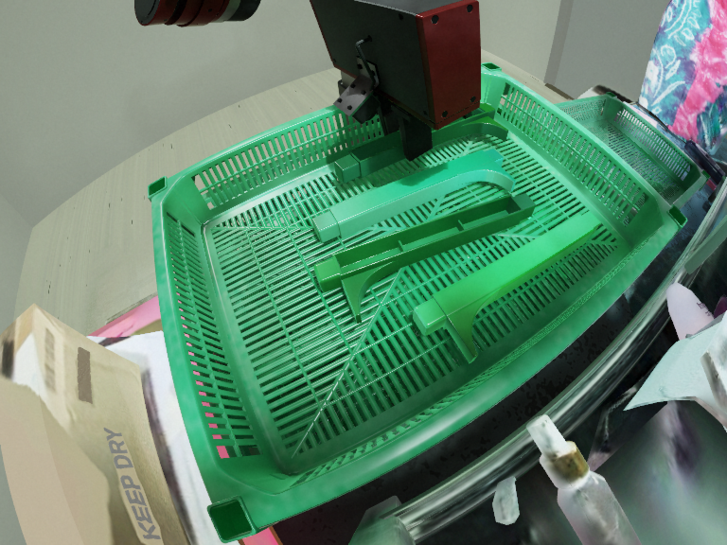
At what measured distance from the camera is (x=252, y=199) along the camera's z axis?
31.2 centimetres

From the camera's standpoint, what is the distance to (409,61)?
17.1 centimetres

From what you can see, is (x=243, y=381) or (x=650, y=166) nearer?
(x=243, y=381)

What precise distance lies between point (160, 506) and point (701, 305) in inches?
16.00

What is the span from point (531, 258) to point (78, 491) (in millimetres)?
309

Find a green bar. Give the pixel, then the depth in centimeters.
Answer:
[381, 149], 30.5 centimeters

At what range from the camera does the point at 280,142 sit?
0.287 metres

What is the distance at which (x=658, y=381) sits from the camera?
0.133m

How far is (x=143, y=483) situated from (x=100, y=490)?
37 millimetres

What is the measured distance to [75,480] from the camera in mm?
84

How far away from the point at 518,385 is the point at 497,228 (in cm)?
15.1

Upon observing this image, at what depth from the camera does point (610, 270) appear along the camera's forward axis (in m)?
0.240

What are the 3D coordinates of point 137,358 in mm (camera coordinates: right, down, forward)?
(-177, 67, 210)

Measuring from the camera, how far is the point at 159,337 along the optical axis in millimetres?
220

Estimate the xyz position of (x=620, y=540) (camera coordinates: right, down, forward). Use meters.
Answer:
(0.148, 0.155, 0.102)

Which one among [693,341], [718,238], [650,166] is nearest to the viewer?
[693,341]

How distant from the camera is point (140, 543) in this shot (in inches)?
3.48

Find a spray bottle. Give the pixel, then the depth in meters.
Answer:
(577, 486), 0.129 meters

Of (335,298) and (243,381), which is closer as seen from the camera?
(243,381)

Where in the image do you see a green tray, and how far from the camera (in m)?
(233, 495), 0.125 m
